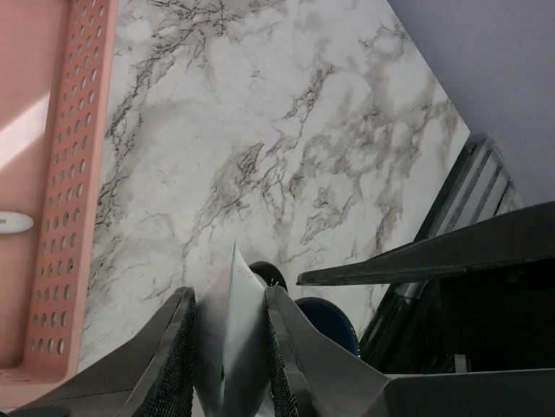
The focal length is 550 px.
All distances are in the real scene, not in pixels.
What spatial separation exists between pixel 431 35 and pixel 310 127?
265 mm

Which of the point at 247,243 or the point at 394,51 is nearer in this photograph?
the point at 247,243

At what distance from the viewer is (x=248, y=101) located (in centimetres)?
51.0

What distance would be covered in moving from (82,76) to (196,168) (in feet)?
0.429

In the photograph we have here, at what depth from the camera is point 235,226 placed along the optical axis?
476 millimetres

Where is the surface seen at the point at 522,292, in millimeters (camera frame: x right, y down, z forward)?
(104, 36, 234)

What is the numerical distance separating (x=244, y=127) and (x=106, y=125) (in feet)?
0.428

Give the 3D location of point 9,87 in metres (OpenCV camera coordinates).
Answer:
(-0.184, -0.083, 0.377)

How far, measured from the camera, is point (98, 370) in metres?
0.088

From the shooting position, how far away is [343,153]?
57.7cm

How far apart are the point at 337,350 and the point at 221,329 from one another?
2.5 cm

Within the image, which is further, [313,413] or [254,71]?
[254,71]

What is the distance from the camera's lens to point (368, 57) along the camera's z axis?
2.075 feet

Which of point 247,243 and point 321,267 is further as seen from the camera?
point 321,267

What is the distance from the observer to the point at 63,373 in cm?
29.1

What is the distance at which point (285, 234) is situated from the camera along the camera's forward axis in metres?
0.508

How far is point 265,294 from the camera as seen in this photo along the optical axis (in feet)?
0.445
